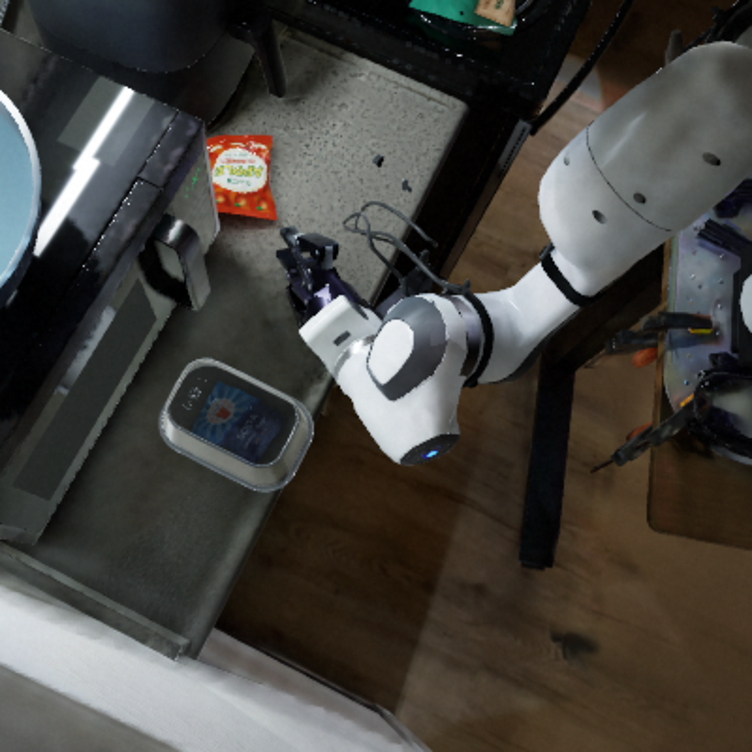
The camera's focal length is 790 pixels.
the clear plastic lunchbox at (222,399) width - 193 millimetres
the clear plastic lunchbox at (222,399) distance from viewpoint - 954 millimetres
